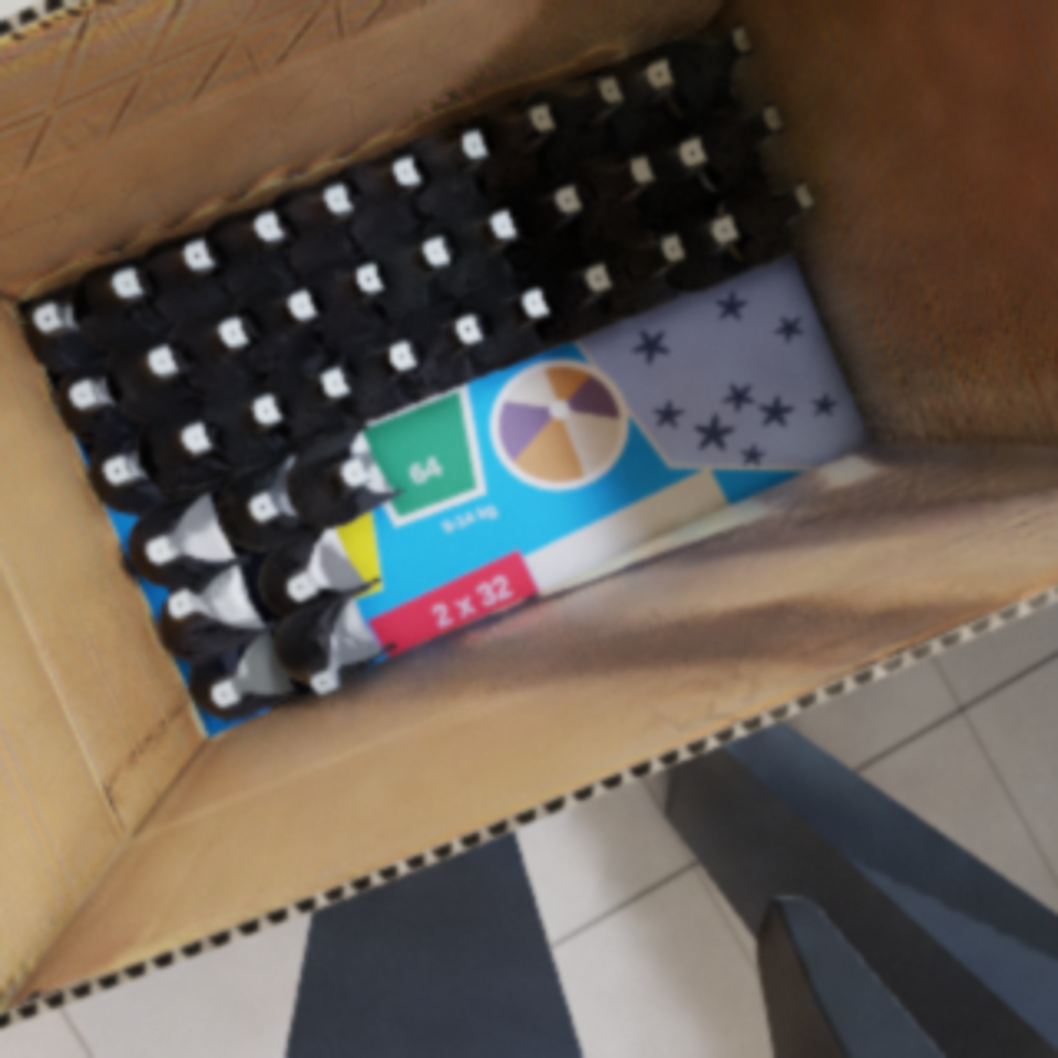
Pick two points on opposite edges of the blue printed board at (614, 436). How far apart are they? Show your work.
Real size ≈ 31.1 cm
Opposite edges: (347, 553), (829, 343)
Size in the image = √((829 - 347)² + (553 - 343)²) = 526 px
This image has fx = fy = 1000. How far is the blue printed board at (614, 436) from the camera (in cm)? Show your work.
Distance = focal length · real size / size in the image = 1000 · 31.1 / 526 = 59.1 cm
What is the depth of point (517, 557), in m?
0.597
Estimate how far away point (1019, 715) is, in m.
1.304
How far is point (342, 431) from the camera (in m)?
0.576
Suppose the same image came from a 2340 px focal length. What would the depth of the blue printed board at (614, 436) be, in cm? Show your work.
Distance = focal length · real size / size in the image = 2340 · 31.1 / 526 = 138.4 cm
